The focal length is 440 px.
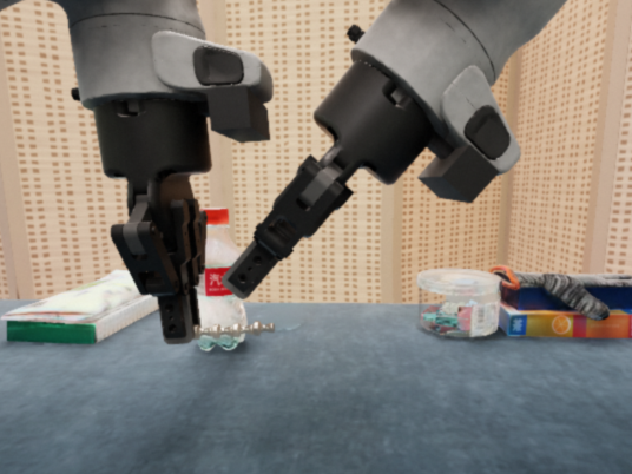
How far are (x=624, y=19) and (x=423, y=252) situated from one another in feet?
2.307

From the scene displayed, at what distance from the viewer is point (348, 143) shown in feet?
0.918

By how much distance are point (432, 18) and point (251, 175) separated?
1048 mm

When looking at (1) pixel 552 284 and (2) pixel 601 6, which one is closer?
(1) pixel 552 284

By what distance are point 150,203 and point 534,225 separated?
4.141 ft

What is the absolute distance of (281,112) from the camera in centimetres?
124.0

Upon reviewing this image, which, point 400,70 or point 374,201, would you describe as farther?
point 374,201

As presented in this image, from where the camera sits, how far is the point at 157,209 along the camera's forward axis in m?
0.301

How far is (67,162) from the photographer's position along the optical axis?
1154mm

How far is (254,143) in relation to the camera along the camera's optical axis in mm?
1268

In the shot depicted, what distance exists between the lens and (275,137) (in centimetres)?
125.2

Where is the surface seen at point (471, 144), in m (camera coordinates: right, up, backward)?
(0.098, 0.058, -0.280)

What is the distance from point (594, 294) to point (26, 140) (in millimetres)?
1228

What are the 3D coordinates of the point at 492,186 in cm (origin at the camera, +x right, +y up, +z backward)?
(57.6, 16.2, -143.6)

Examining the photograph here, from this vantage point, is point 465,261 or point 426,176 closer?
point 426,176

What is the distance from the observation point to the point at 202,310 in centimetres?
48.1

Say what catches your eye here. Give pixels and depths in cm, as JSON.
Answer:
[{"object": "white plastic package", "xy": [84, 298], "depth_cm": 57.0}, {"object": "clear jar", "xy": [449, 323], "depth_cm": 51.7}]

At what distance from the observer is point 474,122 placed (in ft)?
0.906
